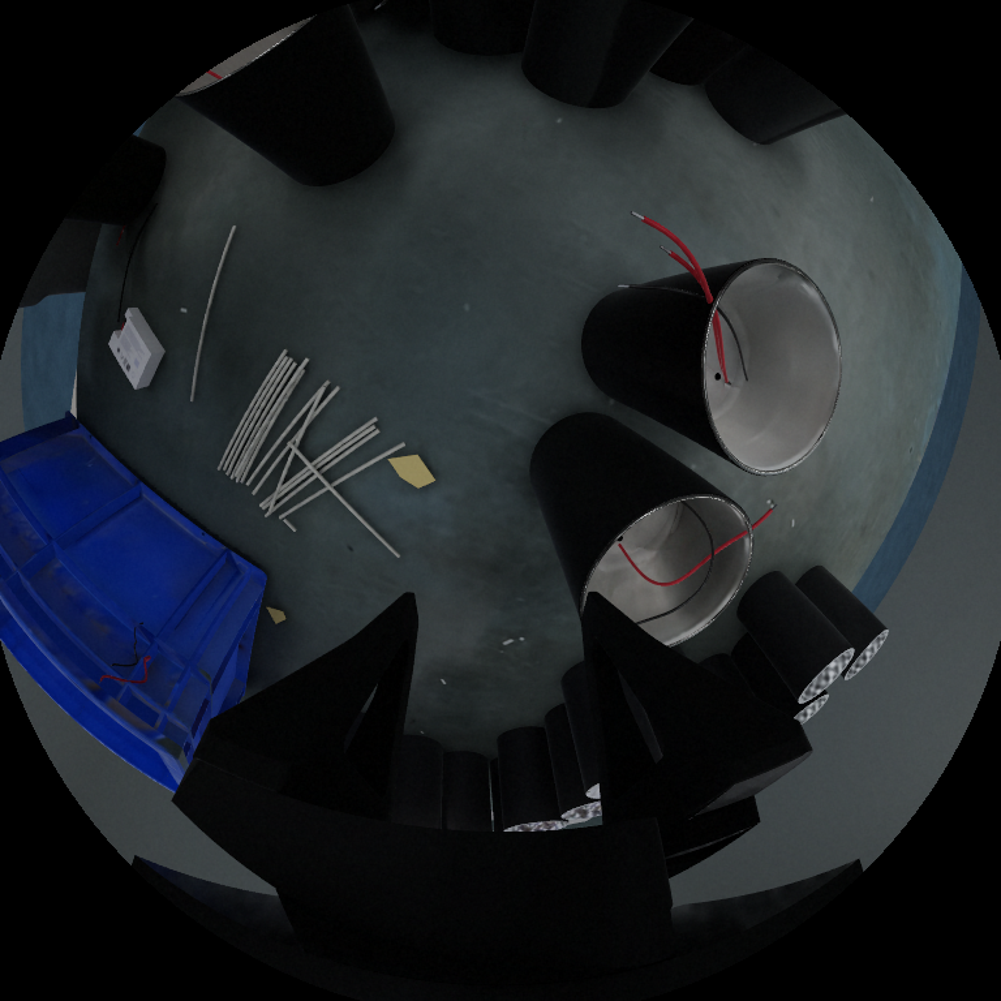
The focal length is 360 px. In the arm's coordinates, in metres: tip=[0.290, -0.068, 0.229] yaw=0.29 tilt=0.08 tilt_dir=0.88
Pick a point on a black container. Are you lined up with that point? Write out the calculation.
Black container: at (626, 524)
Where the gripper would land: (484, 443)
Error right in the image ≈ 0.050 m
Error up in the image ≈ 0.015 m, after correcting for the viewing angle (in raw pixels, the point is below the landing spot)
Image right, in the arm's axes = (cos(yaw), sin(yaw)) = (cos(0.29), sin(0.29)) = (0.958, 0.286)
Image up, in the arm's axes = (-sin(yaw), cos(yaw)) = (-0.286, 0.958)
Move = error right * image right + error up * image up = 0.050 * (0.958, 0.286) + 0.015 * (-0.286, 0.958) = (0.044, 0.029) m
Goal = tip + move = (0.290, -0.068) + (0.044, 0.029) = (0.334, -0.039) m
Length of the move = sqrt(0.044^2 + 0.029^2) = 0.053 m
Lined up (within 0.02 m)? 0.053 >= 0.02, so no
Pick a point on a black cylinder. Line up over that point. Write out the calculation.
Black cylinder: at (772, 618)
Where the gripper would land: (484, 443)
Error right in the image ≈ 0.339 m
Error up in the image ≈ -0.173 m
Image right, in the arm's axes = (cos(yaw), sin(yaw)) = (cos(0.29), sin(0.29)) = (0.958, 0.286)
Image up, in the arm's axes = (-sin(yaw), cos(yaw)) = (-0.286, 0.958)
Move = error right * image right + error up * image up = 0.339 * (0.958, 0.286) + (-0.173) * (-0.286, 0.958) = (0.374, -0.069) m
Goal = tip + move = (0.290, -0.068) + (0.374, -0.069) = (0.664, -0.137) m
Length of the move = sqrt(0.374^2 + (-0.069)^2) = 0.380 m
Lined up to begin with (within 0.02 m)? 0.380 >= 0.02, so no
